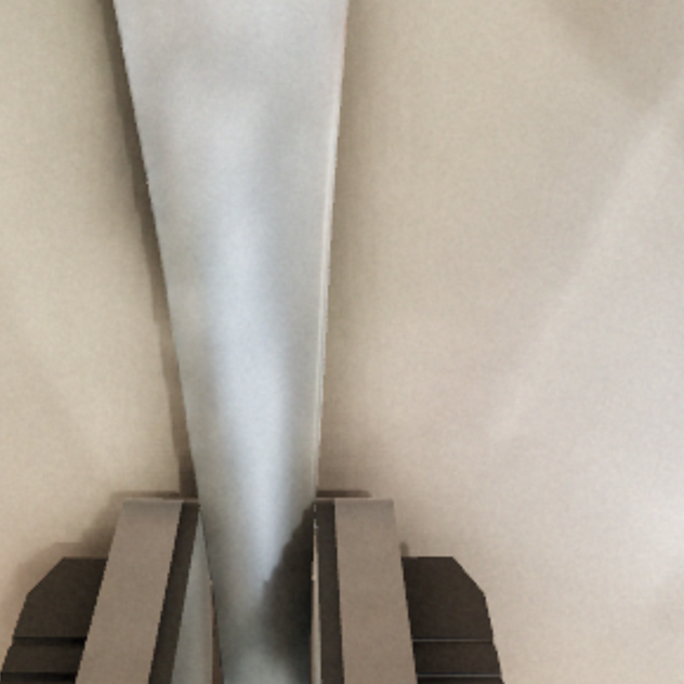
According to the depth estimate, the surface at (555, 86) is 10.0 centimeters from the camera.
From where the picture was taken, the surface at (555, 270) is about 10.7 centimeters away.
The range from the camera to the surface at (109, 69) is 9.7 centimeters.
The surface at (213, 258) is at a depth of 9.7 centimeters.
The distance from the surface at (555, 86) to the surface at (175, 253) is 3.2 centimeters.
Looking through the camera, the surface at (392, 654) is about 8.9 centimeters away.
